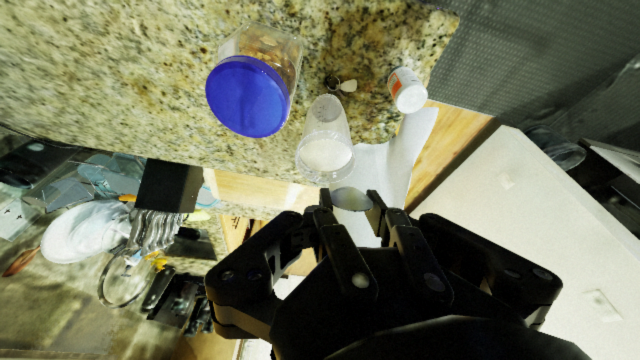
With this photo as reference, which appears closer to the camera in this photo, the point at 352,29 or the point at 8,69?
the point at 352,29

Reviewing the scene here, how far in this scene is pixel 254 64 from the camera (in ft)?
0.824

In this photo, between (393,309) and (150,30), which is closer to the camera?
(393,309)

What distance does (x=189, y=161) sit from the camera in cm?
61.3

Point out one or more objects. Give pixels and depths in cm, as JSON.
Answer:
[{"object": "metal spoon", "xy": [354, 203], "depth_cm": 13.5}, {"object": "tall clear plastic container", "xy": [322, 125], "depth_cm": 33.6}, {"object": "white bottle", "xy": [409, 96], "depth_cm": 34.0}, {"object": "knife block", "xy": [171, 193], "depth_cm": 64.1}]

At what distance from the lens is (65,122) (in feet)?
1.722

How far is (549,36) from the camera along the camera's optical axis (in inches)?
45.09

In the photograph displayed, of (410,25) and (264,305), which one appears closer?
(264,305)

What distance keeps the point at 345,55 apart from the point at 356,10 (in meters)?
0.068

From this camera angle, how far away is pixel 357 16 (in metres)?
0.346

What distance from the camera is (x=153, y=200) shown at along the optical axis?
631mm

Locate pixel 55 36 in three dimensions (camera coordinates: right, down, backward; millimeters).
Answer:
(-498, -270, -383)

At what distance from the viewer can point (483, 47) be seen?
1194 mm

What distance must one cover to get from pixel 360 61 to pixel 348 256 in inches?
16.40

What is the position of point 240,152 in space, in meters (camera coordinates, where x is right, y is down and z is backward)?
(-0.226, -0.078, -0.580)

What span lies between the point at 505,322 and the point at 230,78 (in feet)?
1.015

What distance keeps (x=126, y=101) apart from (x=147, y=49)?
15.9 cm

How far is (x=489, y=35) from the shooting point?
115.1 cm
